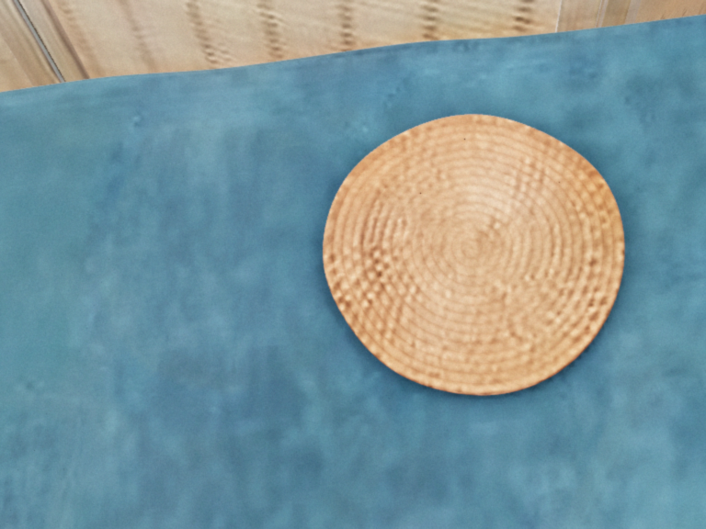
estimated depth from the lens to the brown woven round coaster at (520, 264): 20 inches
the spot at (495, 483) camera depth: 18 inches
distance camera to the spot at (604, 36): 22 inches
